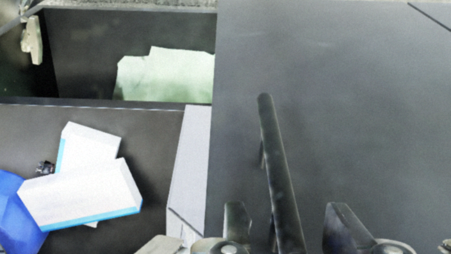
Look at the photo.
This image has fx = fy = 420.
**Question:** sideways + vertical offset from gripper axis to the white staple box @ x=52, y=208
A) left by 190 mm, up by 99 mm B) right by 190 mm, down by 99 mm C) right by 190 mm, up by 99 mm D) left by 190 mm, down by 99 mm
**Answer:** D

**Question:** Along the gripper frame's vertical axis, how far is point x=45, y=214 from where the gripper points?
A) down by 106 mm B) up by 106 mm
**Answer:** A

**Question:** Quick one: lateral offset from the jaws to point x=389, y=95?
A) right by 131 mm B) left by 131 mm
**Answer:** A

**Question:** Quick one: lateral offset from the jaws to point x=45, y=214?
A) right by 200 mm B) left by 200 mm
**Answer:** B

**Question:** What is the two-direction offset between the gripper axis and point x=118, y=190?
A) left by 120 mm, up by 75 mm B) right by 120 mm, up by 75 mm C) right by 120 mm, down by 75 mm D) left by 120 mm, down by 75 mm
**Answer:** D

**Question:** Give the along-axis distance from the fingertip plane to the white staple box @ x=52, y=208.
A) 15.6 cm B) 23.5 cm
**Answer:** B

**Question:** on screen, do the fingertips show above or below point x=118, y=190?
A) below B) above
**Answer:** A

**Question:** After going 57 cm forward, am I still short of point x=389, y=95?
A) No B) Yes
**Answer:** A

